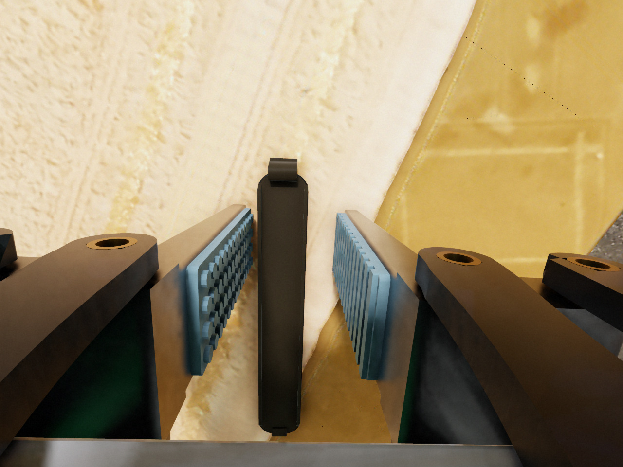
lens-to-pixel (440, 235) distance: 5 in
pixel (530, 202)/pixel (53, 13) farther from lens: pixel (530, 202)
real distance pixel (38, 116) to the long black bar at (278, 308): 4 in
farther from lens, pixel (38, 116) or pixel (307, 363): pixel (307, 363)
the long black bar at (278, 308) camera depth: 5 in
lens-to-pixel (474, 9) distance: 4 in
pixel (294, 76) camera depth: 4 in
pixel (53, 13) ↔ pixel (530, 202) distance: 7 in
